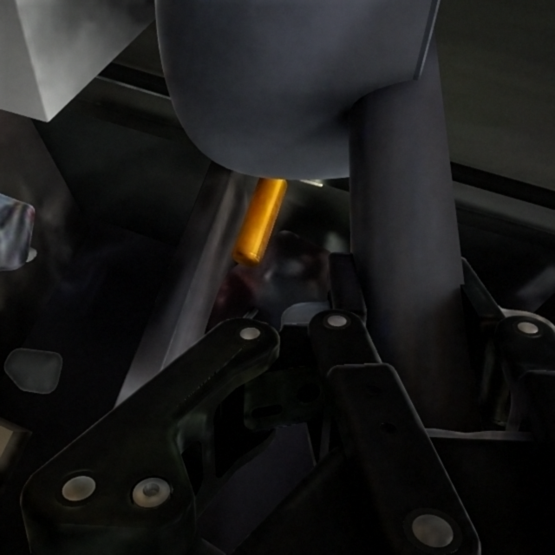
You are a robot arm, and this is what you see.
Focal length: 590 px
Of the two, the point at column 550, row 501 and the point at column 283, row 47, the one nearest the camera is the point at column 550, row 501.
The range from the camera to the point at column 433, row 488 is 78 mm.
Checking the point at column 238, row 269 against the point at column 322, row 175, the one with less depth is the point at column 322, row 175.
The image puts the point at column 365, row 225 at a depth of 161 mm.
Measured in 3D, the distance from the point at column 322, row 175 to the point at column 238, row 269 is 516 mm.
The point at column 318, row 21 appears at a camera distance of 162 mm.
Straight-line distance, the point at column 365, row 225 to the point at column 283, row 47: 56 mm.
